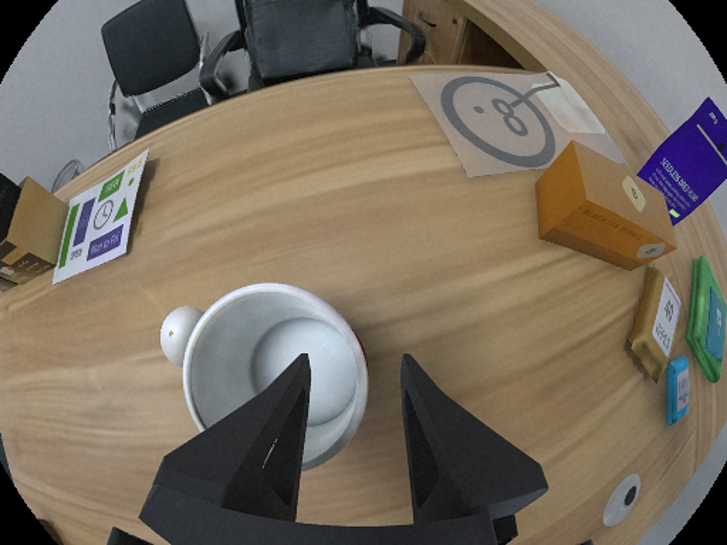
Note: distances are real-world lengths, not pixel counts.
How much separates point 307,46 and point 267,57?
126mm

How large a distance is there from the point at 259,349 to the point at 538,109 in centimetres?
44.9

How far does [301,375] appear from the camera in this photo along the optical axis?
0.325 feet

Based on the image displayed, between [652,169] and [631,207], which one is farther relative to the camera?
[652,169]

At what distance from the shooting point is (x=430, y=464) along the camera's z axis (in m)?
0.085

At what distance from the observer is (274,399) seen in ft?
0.245

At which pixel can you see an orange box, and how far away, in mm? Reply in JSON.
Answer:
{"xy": [611, 195], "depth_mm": 169}

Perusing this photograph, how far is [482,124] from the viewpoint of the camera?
281mm

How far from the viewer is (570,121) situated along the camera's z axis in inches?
11.71

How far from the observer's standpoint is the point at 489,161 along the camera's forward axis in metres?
0.264

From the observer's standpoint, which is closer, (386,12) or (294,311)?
(294,311)

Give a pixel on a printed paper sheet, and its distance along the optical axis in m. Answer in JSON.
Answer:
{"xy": [94, 244], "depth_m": 0.231}

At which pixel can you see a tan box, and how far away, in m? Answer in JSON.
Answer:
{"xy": [48, 222], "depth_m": 0.209}

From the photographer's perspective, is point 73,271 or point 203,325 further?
point 73,271

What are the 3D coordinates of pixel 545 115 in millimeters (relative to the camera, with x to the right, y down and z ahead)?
(258, -222, 297)

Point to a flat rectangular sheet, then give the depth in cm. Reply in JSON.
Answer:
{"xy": [545, 118], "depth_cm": 29.5}

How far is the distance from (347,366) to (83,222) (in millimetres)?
395

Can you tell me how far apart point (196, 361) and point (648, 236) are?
361mm

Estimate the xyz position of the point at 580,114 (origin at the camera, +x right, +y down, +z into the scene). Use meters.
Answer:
(0.345, -0.253, 0.305)

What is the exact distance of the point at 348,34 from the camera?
64.4 cm

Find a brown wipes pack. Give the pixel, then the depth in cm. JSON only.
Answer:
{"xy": [656, 321], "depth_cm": 18.3}

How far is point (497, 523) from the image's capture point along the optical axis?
0.148 ft
